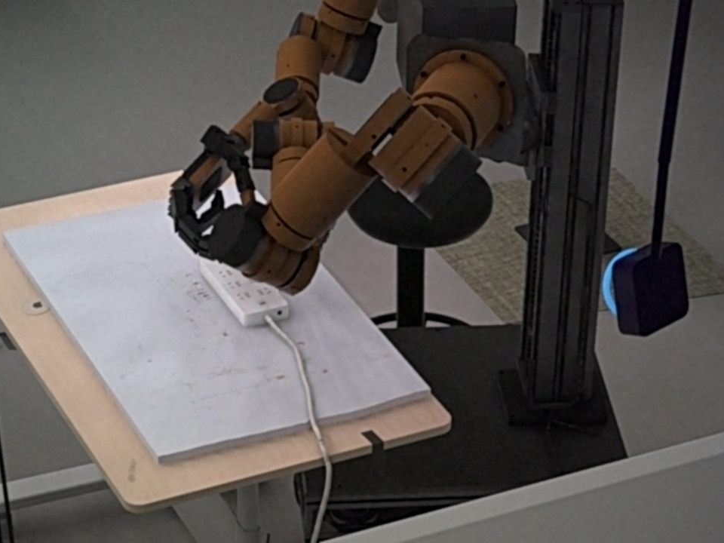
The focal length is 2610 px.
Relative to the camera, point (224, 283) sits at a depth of 4.72 m.
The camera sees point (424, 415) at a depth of 4.46 m.
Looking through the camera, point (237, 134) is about 4.75 m away.
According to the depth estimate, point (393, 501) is 4.71 m from the camera.
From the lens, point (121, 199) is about 5.06 m away.
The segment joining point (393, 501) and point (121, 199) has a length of 0.84 m.
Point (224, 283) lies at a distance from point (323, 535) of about 0.49 m.
